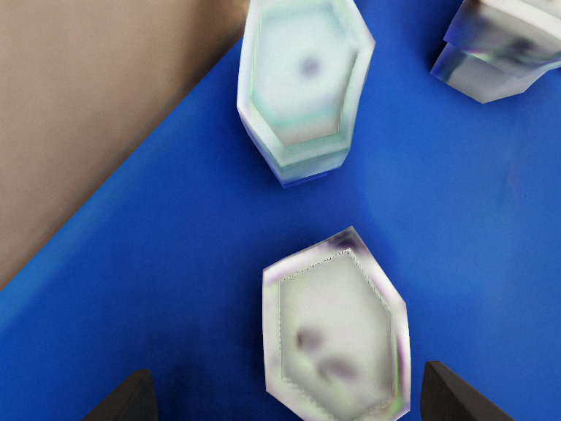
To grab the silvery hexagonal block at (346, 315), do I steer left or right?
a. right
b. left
a
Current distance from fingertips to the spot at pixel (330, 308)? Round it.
2 cm
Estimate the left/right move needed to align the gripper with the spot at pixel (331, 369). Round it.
1 cm to the right
